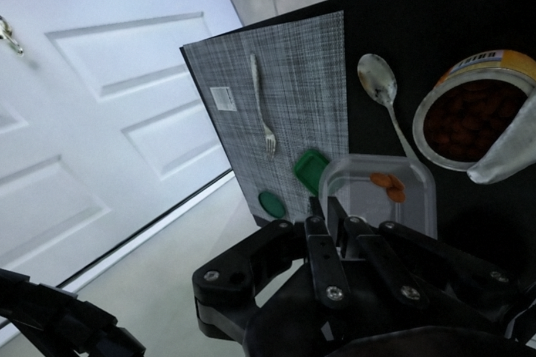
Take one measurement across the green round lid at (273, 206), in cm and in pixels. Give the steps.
True size ≈ 8.8 cm
Opposite edges: (260, 193), (284, 217)
Size in pixels = sqrt((284 - 260)^2 + (217 - 193)^2) = 34 px
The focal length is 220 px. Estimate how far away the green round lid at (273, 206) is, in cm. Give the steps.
Depth = focal length * true size / size in pixels = 220 * 8.8 / 34 = 56.9 cm
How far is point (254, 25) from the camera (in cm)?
31.1
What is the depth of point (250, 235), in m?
0.110
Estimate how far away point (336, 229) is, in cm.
14.1
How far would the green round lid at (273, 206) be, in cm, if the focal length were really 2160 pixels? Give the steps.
Depth = focal length * true size / size in pixels = 2160 * 8.8 / 34 = 559.1 cm
